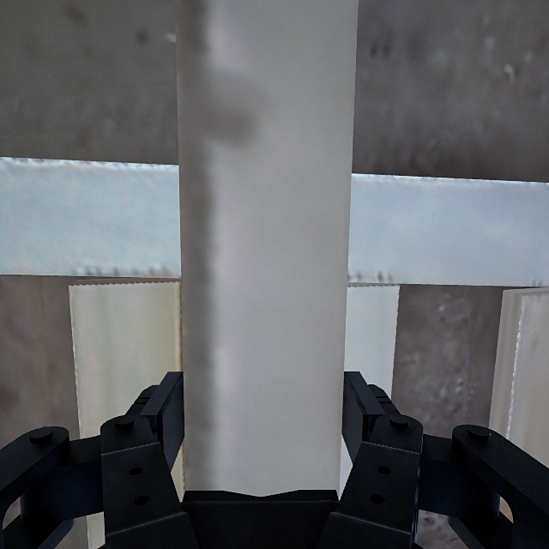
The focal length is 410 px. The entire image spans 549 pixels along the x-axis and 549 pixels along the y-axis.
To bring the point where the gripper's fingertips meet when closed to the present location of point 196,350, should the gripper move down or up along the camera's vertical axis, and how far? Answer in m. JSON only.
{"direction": "up", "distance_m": 0.020}

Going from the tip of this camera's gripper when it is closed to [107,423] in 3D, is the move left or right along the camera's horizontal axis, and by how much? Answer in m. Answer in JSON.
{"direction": "left", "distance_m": 0.040}

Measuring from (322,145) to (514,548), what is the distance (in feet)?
0.373

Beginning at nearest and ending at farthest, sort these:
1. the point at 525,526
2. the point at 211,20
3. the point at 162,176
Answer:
the point at 525,526
the point at 211,20
the point at 162,176

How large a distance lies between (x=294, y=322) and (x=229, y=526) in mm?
74

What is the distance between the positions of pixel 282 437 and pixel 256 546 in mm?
78

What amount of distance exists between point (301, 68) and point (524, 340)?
0.259 m

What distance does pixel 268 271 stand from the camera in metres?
0.136

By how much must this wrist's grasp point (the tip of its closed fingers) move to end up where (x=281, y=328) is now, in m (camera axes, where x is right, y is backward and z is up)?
(0.006, 0.010, 0.028)

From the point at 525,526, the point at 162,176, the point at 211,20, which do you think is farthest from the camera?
the point at 162,176

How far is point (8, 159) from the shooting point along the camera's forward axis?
0.265m

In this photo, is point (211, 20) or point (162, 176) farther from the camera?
point (162, 176)

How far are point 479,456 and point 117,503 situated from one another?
7.7 cm

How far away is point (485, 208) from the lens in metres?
0.274

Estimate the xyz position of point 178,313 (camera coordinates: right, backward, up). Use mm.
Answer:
(-67, -283, -27)

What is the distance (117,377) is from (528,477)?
0.869 ft

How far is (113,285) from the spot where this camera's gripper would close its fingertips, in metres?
0.173

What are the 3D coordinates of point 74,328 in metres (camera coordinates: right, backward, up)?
(-0.140, -0.283, -0.037)

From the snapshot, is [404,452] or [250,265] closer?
[404,452]

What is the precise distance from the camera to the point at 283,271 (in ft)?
0.447

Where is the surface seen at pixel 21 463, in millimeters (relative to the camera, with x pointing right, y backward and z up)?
(-55, -89, -41)

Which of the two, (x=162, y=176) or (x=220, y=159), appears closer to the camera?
(x=220, y=159)

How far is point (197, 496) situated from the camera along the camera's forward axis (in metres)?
0.081

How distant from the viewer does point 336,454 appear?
146 millimetres

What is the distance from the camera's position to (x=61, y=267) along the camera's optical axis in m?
0.277

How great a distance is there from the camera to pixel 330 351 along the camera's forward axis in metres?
0.140

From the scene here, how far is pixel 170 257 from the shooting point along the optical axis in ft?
0.907
